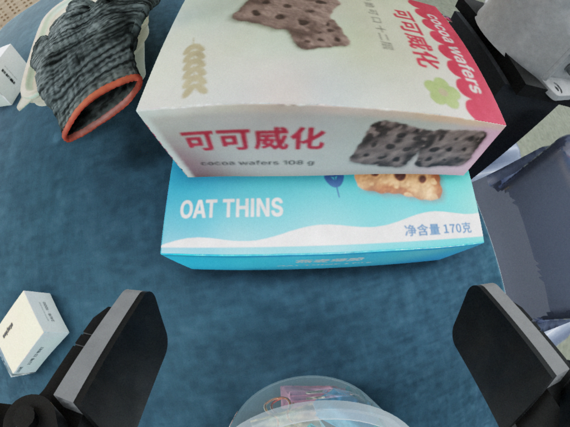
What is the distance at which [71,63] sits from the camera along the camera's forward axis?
0.137 metres

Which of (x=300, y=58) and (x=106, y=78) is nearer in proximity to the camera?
(x=300, y=58)

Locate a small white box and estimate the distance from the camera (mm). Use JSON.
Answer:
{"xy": [33, 342], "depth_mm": 124}

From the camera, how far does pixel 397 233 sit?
12.5cm

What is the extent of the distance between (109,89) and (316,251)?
14.5 cm

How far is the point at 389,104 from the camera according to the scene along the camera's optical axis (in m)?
0.093

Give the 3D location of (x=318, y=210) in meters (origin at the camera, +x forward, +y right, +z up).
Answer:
(0.129, 0.015, 0.001)

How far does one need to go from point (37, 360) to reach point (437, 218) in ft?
0.907

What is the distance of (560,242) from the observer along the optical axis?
21.8 cm

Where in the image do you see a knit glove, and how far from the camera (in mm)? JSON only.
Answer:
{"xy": [92, 80], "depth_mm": 135}

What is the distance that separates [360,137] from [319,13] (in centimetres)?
6.8

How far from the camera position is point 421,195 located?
5.14 inches

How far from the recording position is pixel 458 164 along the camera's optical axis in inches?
4.90

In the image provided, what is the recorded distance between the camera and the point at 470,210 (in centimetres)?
12.9

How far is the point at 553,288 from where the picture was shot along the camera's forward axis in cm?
23.1

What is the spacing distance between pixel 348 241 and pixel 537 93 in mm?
317

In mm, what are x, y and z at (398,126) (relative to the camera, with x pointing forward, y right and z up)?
(100, 43, 33)

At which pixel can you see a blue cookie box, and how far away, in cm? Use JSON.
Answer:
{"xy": [311, 210], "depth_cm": 12.9}

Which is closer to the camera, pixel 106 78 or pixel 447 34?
pixel 447 34

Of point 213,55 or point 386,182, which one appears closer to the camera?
point 213,55
